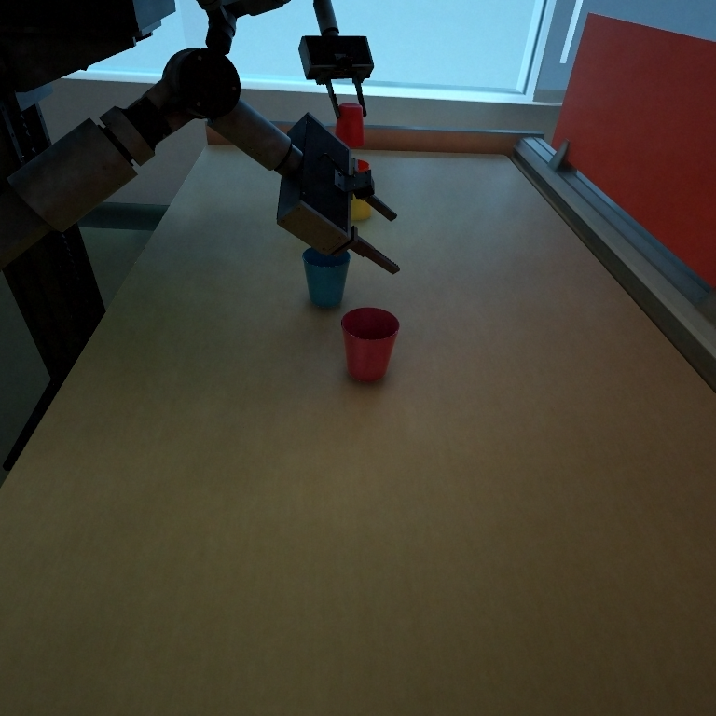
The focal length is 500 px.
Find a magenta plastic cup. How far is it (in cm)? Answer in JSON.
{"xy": [376, 338], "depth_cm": 70.8}
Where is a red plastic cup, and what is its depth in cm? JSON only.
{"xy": [350, 117], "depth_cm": 115.0}
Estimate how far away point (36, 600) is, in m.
0.444
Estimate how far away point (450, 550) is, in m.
0.501
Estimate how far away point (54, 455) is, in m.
0.569
